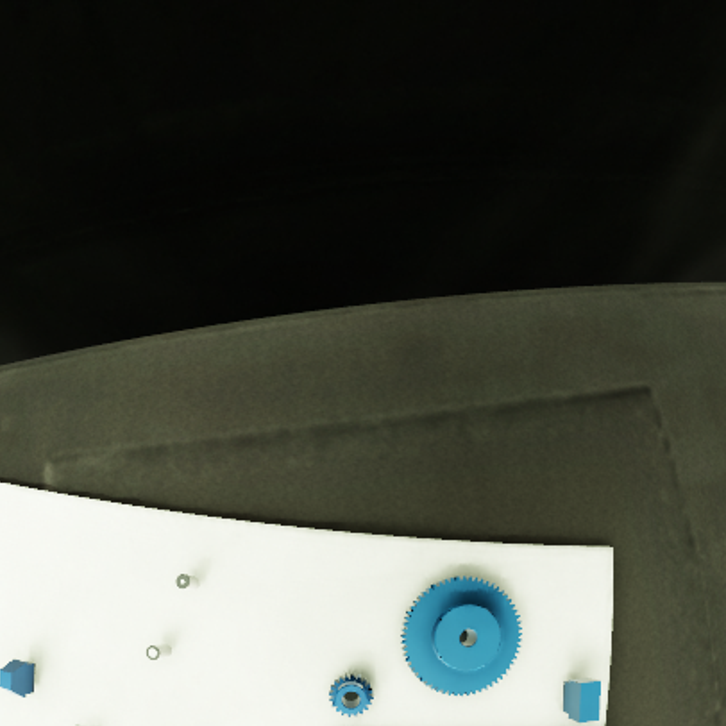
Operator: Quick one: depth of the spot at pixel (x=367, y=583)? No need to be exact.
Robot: It's about 0.25 m away.
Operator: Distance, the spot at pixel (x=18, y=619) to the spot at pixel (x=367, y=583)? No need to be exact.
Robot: It comes to 0.21 m.
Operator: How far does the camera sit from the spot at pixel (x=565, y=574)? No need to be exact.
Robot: Close to 0.25 m.
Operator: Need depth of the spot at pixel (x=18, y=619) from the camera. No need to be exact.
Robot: The camera is 0.23 m from the spot at pixel (x=18, y=619).
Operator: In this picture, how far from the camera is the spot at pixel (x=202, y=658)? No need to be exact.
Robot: Approximately 0.23 m.
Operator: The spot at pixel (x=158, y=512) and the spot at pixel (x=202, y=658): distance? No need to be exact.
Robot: Best guess: 0.08 m.
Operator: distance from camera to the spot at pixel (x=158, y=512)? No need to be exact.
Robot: I'd say 0.26 m.
